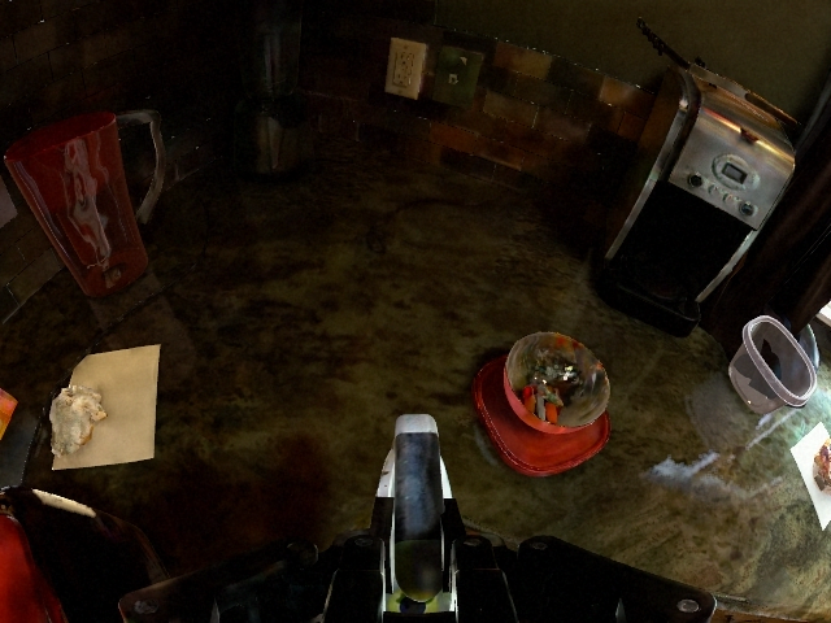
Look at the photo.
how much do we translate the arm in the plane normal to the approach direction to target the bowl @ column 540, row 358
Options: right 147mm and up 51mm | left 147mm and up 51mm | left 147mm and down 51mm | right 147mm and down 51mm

right 147mm and up 51mm

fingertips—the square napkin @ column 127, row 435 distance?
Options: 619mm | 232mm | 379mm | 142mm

379mm

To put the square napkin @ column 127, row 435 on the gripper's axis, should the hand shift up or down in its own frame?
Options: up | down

down

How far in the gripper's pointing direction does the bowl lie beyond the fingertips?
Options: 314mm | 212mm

314mm

